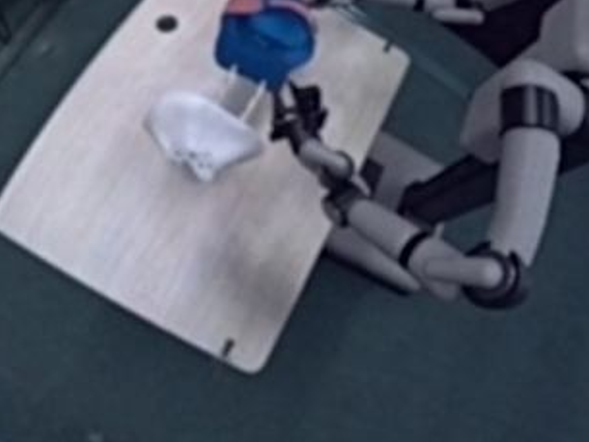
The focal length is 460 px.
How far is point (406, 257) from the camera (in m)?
0.625
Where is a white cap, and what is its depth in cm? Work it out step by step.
Pixel: (199, 141)
Opposite edges: (150, 104), (240, 163)
Span in pixels = √((240 − 150)² + (163 − 104)²) = 108 px
Physical span ≈ 15.5 cm
Distance from the camera = focal length × physical span ÷ span in pixels = 460 × 15.5 ÷ 108 = 66.0 cm
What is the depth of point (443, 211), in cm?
128.5
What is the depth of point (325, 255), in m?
1.524
